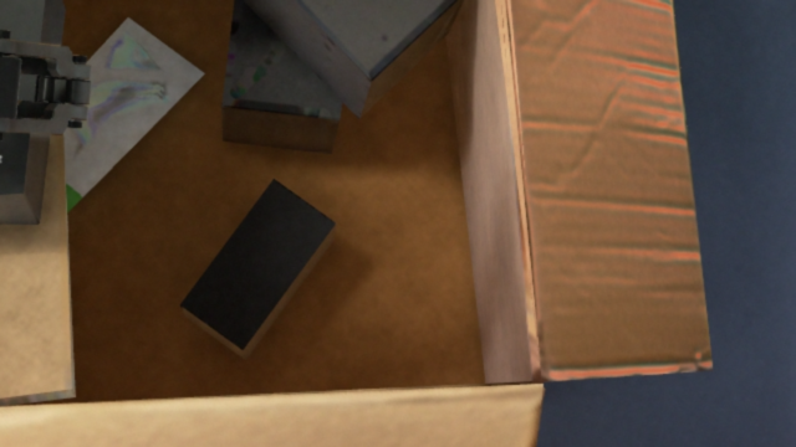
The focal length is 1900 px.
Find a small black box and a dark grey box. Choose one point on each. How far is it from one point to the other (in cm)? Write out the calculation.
Small black box: pixel (256, 261), depth ≈ 112.6 cm
Dark grey box: pixel (263, 104), depth ≈ 110.8 cm
Offset in the image plane ≈ 9.2 cm
Depth offset = 112.6 - 110.8 = 1.8 cm
Distance = √(offset in the image plane² + depth offset²) = √(9.2² + 1.8²) = 9.4 cm
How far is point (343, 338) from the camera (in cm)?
119.2
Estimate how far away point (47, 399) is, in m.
0.904
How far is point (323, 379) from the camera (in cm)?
118.8
